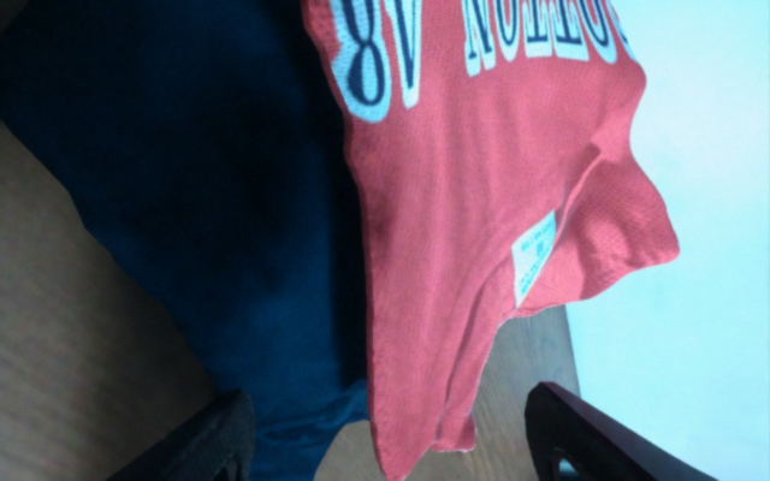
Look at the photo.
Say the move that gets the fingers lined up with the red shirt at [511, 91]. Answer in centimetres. right by 5.3 cm, up by 5.3 cm
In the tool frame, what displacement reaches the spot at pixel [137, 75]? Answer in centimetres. left by 6.8 cm, up by 6.3 cm, forward by 5.9 cm
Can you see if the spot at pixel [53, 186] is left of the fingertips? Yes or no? yes
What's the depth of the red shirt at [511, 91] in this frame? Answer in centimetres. about 18.2 cm
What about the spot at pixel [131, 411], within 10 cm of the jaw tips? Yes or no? no
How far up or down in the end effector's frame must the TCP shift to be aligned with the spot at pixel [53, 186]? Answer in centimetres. up by 2.1 cm
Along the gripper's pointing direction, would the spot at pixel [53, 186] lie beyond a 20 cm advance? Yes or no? no
